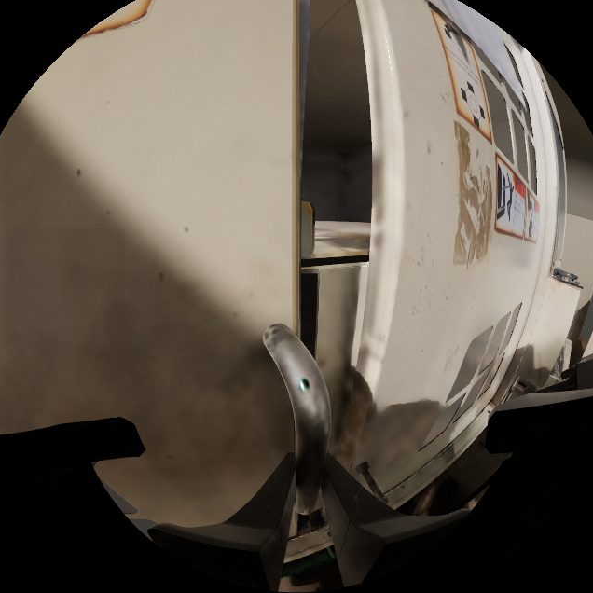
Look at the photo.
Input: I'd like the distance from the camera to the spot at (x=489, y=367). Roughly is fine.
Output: Roughly 28 centimetres
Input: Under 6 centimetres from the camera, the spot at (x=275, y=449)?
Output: No
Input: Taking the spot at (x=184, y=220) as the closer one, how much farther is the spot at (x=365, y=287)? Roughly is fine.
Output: Roughly 8 centimetres
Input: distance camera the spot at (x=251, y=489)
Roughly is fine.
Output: Roughly 13 centimetres
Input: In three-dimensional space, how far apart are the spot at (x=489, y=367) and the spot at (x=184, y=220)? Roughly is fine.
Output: Roughly 44 centimetres
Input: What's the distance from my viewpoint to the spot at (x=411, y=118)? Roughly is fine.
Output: Roughly 8 centimetres
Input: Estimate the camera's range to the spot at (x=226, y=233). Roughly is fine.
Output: Roughly 7 centimetres
